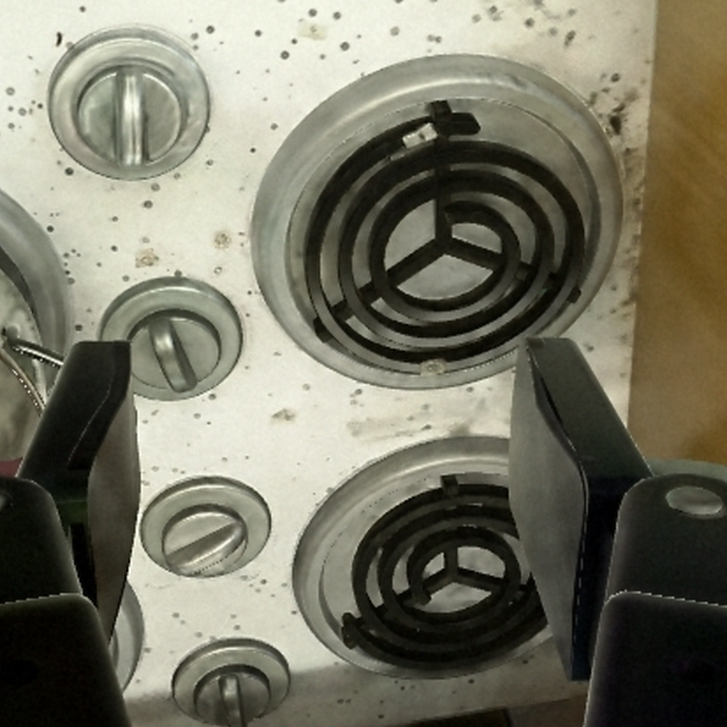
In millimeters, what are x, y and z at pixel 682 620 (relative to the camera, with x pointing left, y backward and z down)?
(-21, -86, 17)

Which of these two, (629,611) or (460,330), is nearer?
(629,611)

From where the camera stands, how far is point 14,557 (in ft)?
0.321

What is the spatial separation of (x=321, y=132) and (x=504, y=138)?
0.065 m

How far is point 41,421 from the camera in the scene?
12.7cm

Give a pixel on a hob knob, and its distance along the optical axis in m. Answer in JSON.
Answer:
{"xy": [215, 530], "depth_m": 0.519}

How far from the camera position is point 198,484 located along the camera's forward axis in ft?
1.682

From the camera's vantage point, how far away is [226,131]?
0.429m

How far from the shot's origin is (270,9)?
1.334 ft

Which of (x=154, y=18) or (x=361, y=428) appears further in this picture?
(x=361, y=428)

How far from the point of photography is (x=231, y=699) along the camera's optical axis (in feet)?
1.854

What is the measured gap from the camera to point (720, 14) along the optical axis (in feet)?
1.248

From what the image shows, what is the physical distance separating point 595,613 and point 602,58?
1.137ft

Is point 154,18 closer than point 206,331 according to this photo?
Yes

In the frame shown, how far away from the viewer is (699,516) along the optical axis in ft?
0.350

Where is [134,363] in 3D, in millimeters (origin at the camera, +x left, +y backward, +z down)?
(84, -464, 0)

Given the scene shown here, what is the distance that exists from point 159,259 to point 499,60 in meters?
0.137

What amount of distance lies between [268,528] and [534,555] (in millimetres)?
399
